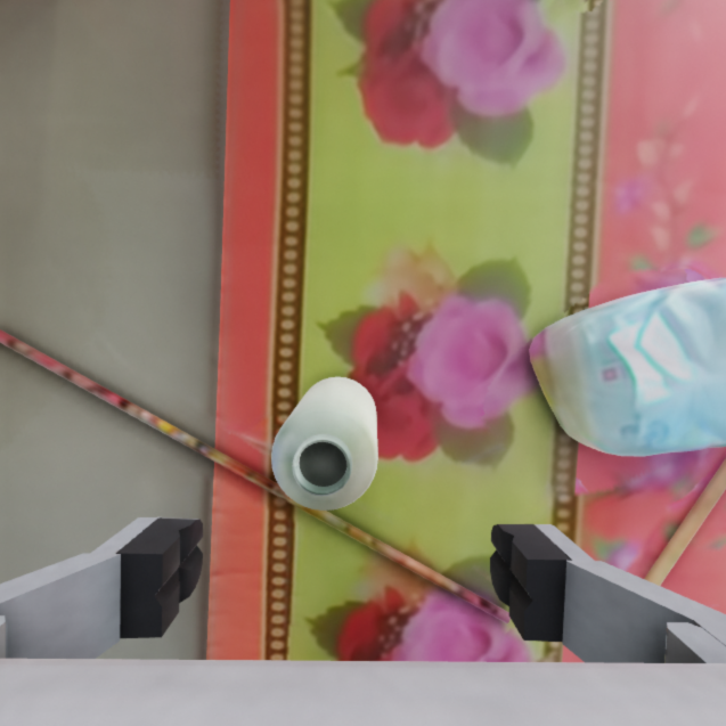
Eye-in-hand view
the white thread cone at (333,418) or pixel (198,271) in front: white thread cone at (333,418)
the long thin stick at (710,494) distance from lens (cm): 24.4
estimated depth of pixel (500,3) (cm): 23.6
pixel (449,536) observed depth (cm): 24.8
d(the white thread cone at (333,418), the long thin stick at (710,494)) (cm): 30.9
